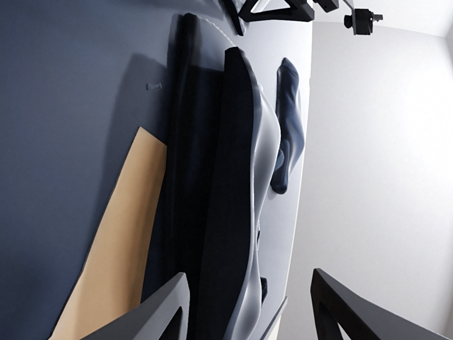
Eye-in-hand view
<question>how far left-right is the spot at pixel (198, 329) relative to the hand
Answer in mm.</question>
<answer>I'd say 34 millimetres to the left.</answer>
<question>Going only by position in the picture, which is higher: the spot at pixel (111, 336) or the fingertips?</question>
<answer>In the picture, the fingertips appear higher than the spot at pixel (111, 336).</answer>
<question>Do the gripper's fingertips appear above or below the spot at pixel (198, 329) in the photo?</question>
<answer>In the photo, the gripper's fingertips are above the spot at pixel (198, 329).</answer>
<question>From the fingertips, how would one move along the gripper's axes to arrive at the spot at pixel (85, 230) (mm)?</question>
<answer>84 millimetres to the left, 15 millimetres up and 16 millimetres forward to get there.</answer>
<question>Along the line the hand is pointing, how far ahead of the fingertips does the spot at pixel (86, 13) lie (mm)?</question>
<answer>The spot at pixel (86, 13) is 36 millimetres ahead.</answer>
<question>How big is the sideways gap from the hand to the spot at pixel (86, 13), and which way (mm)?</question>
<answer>80 millimetres to the left, roughly.</answer>
